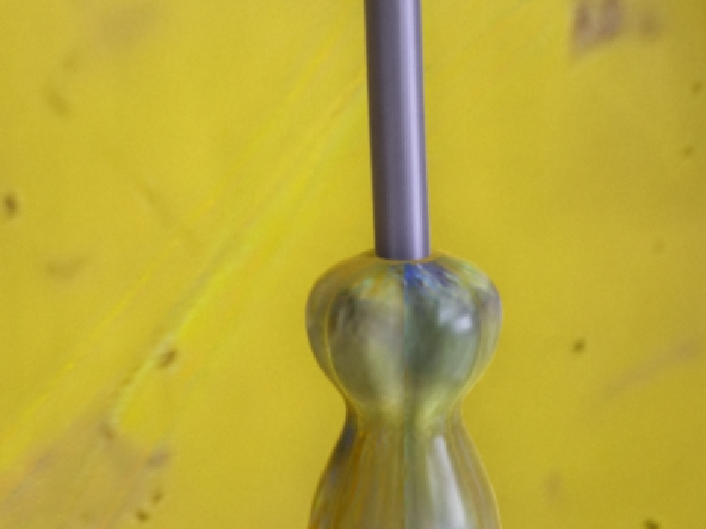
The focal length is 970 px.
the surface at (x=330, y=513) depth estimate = 3.5 inches
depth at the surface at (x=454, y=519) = 3.3 inches
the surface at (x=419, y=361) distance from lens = 3.1 inches
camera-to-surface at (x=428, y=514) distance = 3.3 inches
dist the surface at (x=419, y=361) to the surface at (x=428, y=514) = 0.6 inches
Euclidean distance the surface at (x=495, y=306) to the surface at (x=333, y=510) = 0.9 inches
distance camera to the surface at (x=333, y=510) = 3.5 inches
